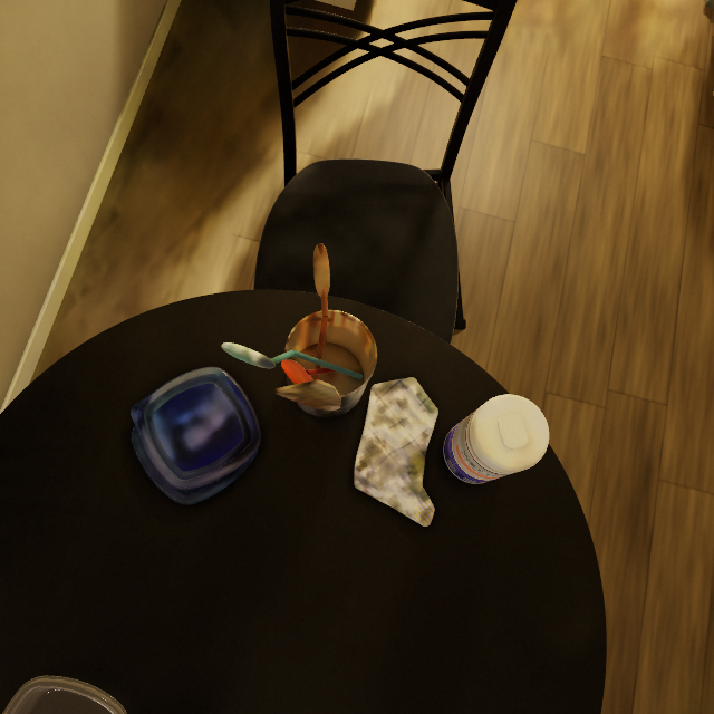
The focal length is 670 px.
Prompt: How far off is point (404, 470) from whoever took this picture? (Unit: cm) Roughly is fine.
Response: 109 cm

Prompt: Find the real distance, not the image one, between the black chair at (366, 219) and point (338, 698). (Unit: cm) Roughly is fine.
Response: 97 cm

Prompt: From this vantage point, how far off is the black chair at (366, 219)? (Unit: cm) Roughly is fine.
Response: 152 cm

